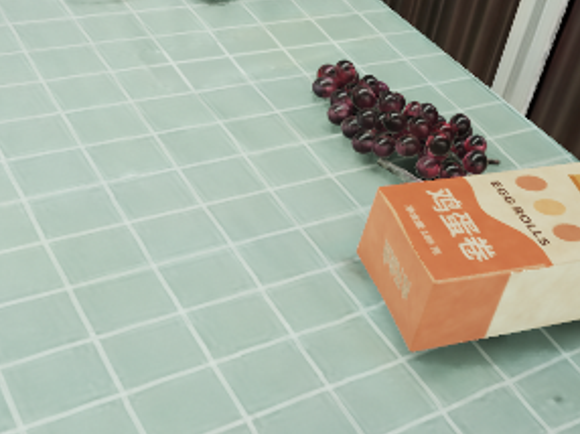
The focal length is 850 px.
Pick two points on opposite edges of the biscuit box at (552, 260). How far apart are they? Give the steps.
Real size ≈ 9.7 cm
Edges: (534, 168), (564, 322)
Apparent size = √((564 − 534)² + (322 − 168)²) = 157 px
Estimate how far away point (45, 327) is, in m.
0.43
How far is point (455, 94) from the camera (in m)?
0.69
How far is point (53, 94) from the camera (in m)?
0.57
